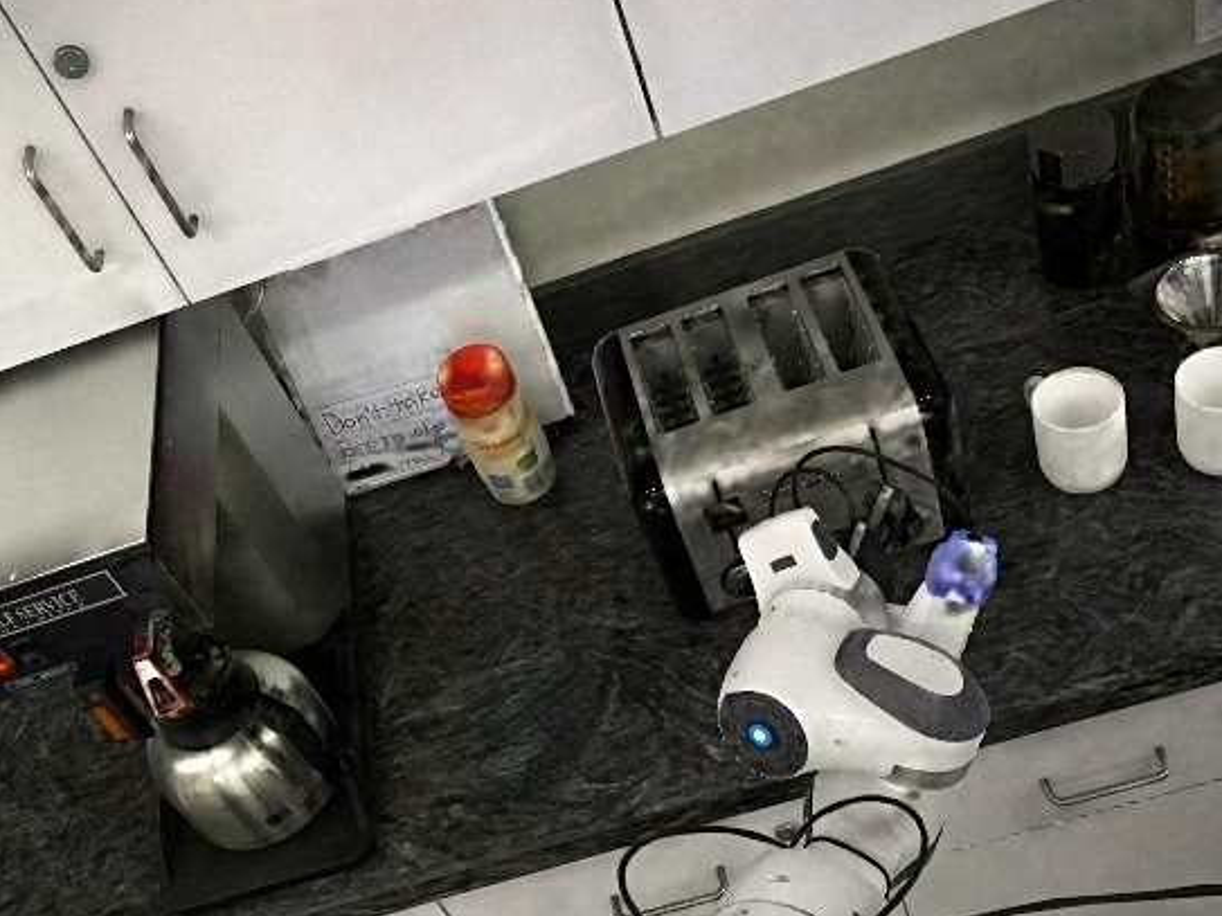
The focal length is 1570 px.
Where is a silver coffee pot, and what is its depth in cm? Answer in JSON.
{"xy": [235, 779], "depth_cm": 138.2}
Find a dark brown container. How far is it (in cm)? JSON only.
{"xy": [1175, 176], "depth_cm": 142.6}
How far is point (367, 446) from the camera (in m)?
1.715
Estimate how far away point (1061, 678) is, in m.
1.312
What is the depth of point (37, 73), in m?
1.118
